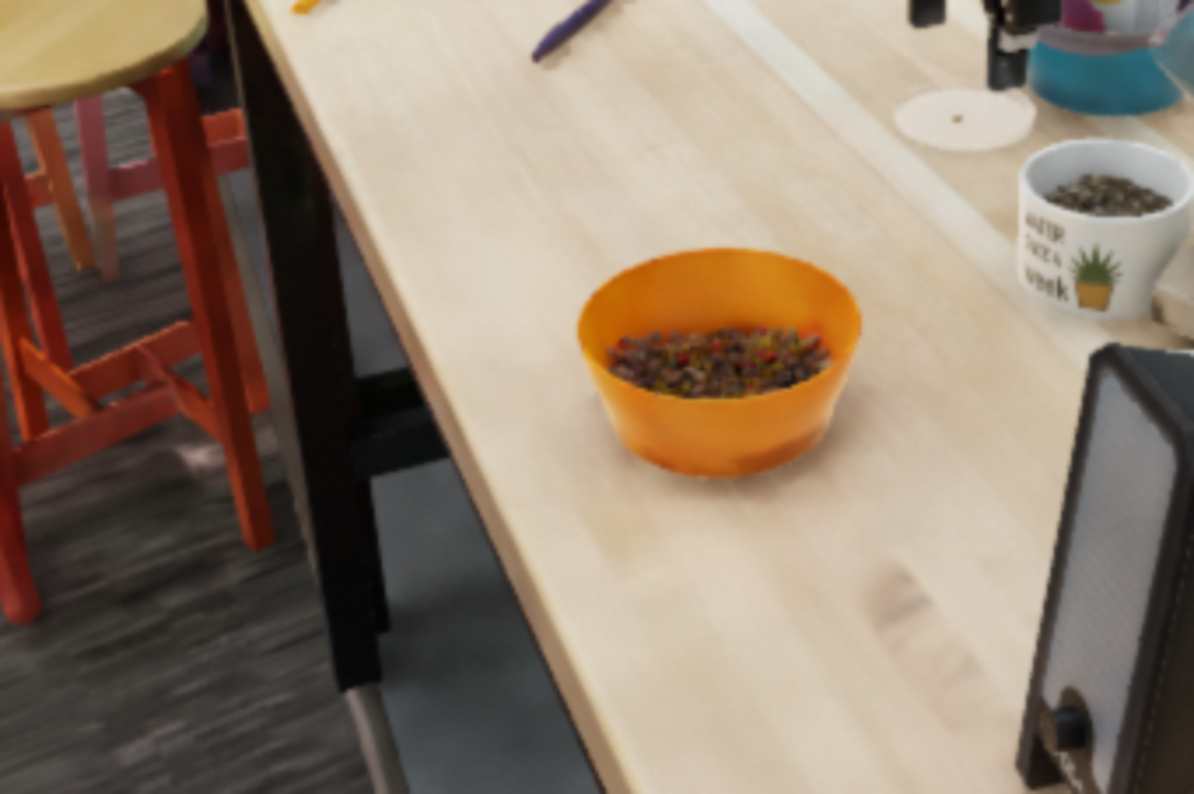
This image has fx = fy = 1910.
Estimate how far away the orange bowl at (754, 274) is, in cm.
77.8
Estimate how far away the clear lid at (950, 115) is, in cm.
106.1
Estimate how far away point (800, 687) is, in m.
0.679
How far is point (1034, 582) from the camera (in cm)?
72.4
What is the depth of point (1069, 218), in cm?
86.2
